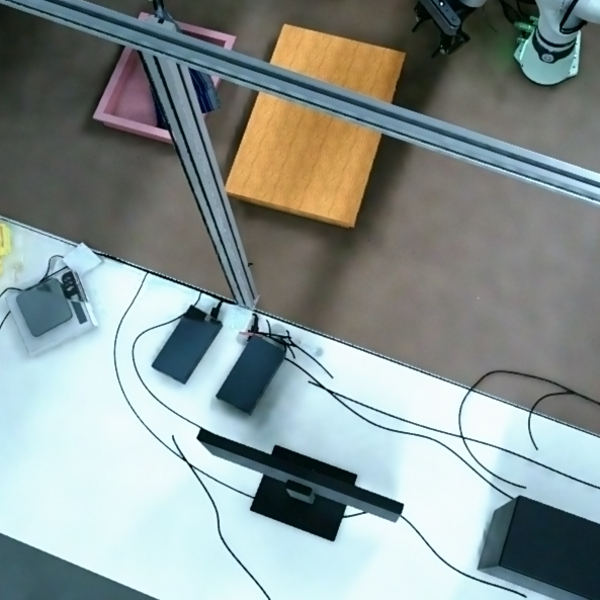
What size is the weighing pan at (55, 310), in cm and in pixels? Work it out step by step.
Physical size ≈ 11.4 cm
Edges: (23, 317), (65, 298)
Size in pixels = √((65 - 23)² + (317 - 298)²) = 46 px
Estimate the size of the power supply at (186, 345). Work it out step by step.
Physical size ≈ 18.9 cm
Edges: (167, 376), (207, 313)
Size in pixels = √((207 - 167)² + (376 - 313)²) = 75 px
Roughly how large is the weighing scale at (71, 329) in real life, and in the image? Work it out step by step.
Physical size ≈ 19.2 cm
Edges: (17, 327), (87, 296)
Size in pixels = √((87 - 17)² + (327 - 296)²) = 77 px
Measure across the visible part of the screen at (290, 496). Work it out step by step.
Physical size ≈ 17.1 cm
Edges: (281, 522), (306, 455)
Size in pixels = √((306 - 281)² + (522 - 455)²) = 72 px
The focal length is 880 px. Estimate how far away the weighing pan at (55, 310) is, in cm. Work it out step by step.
Depth = focal length · physical size / size in pixels = 880 · 11.4 / 46 = 218.1 cm
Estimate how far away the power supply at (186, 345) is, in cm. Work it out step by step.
Depth = focal length · physical size / size in pixels = 880 · 18.9 / 75 = 221.8 cm
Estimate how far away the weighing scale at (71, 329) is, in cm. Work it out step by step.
Depth = focal length · physical size / size in pixels = 880 · 19.2 / 77 = 219.4 cm
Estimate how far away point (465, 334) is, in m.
2.31
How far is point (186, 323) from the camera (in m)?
2.27
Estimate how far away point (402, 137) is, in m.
1.16
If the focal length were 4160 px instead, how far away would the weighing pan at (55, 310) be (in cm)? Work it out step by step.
Depth = focal length · physical size / size in pixels = 4160 · 11.4 / 46 = 1031.0 cm
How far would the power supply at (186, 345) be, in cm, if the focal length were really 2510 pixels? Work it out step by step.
Depth = focal length · physical size / size in pixels = 2510 · 18.9 / 75 = 632.5 cm
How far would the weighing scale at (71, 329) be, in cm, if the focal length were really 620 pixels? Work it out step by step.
Depth = focal length · physical size / size in pixels = 620 · 19.2 / 77 = 154.6 cm
